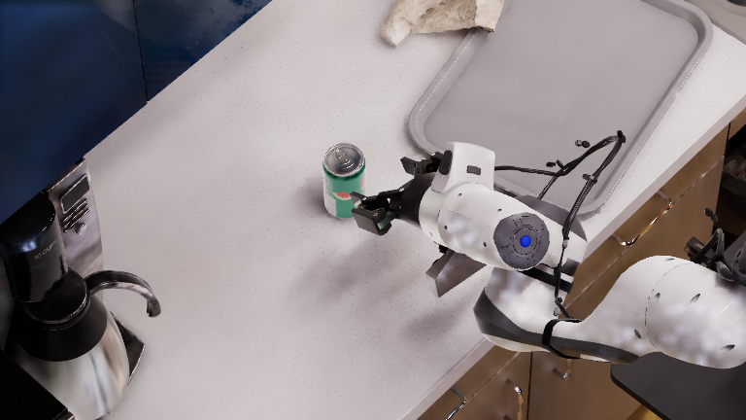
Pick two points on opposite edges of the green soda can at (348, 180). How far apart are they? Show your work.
Physical size ≈ 5.7 cm
Endpoints: (323, 180), (366, 180)
Size in the image = 366 - 323 = 43 px
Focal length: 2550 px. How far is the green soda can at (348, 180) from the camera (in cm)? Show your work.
Distance from the camera = focal length · physical size / size in the image = 2550 · 5.7 / 43 = 338.0 cm
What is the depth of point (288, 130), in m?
3.538
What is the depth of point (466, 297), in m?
3.377
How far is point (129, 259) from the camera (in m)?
3.419
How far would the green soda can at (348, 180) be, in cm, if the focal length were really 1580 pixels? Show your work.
Distance from the camera = focal length · physical size / size in the image = 1580 · 5.7 / 43 = 209.4 cm
